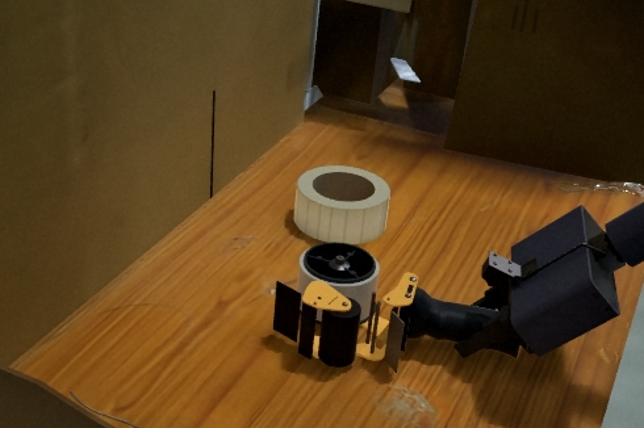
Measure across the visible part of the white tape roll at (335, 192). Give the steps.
Physical span: about 11.1 cm
Opposite edges: (295, 201), (388, 207)
Span in the image = sqrt((388 - 295)^2 + (207 - 201)^2) = 93 px
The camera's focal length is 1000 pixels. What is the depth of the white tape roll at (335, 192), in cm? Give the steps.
Distance = focal length * physical span / span in the image = 1000 * 11.1 / 93 = 119.4 cm
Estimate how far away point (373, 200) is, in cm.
118.6
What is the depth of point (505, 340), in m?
0.959
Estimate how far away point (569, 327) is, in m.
0.890
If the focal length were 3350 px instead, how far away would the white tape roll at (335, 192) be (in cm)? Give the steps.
Distance = focal length * physical span / span in the image = 3350 * 11.1 / 93 = 399.8 cm
